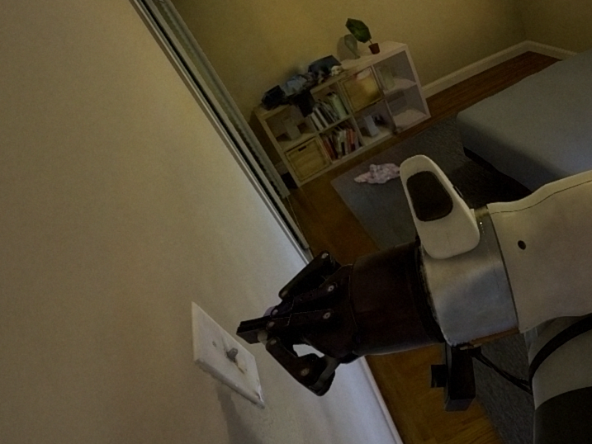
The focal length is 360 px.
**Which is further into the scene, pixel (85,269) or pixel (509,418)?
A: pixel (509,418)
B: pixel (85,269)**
A

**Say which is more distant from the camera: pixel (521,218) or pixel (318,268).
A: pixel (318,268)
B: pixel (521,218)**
A

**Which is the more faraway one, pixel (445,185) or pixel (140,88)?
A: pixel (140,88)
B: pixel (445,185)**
A

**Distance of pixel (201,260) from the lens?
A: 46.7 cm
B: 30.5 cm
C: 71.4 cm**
A

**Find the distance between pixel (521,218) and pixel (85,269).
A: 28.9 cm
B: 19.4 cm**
A

